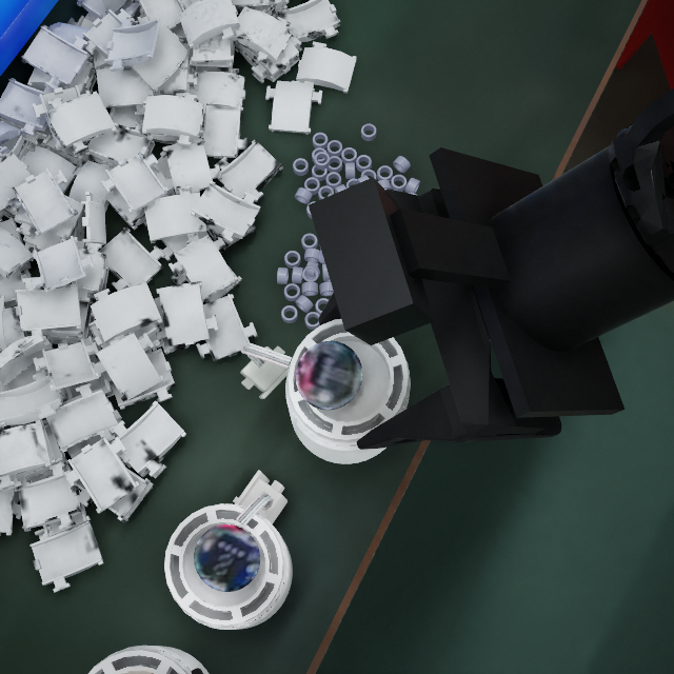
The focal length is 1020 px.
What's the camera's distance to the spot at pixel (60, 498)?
About 496 mm.
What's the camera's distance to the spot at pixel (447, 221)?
About 322 mm.
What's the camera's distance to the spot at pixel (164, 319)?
About 516 mm.
